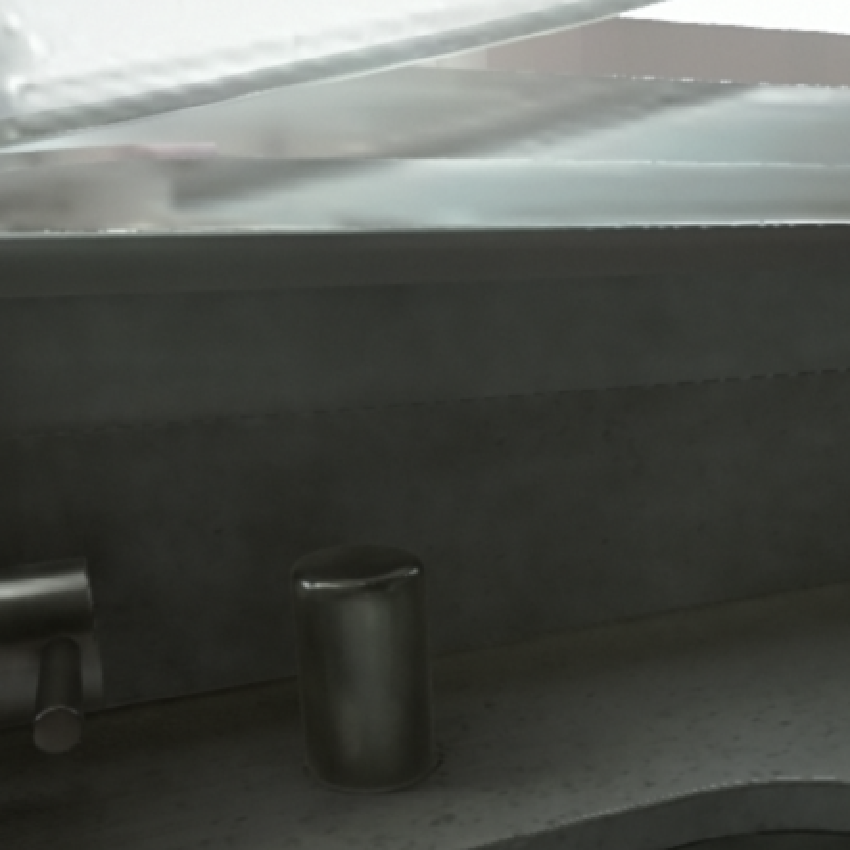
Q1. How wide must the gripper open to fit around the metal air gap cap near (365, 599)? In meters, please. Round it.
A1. 0.04

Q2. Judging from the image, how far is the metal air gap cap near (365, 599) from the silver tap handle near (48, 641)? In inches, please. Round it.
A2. 3

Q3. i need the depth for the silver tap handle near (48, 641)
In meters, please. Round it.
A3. 0.25

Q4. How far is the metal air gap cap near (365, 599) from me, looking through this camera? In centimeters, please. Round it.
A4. 28

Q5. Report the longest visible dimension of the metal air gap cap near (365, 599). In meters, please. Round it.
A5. 0.08

